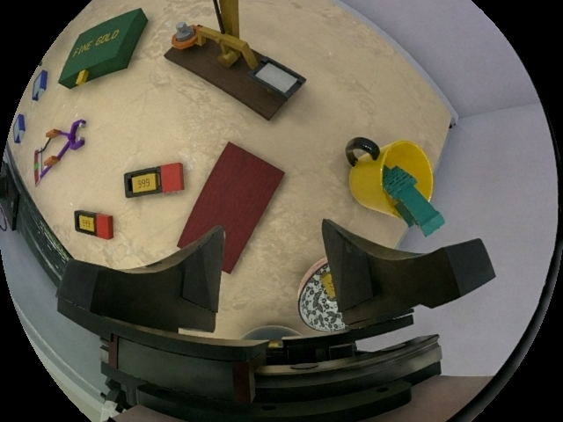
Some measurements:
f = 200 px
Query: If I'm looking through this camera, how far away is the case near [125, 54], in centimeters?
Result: About 17.1 centimeters
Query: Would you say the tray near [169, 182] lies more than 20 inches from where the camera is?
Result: No
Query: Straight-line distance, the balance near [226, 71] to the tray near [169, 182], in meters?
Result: About 0.169 meters
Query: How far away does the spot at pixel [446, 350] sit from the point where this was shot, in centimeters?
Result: About 14.0 centimeters
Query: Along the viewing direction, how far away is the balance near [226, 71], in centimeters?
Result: About 21.3 centimeters
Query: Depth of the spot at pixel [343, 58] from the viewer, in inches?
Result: About 9.7 inches
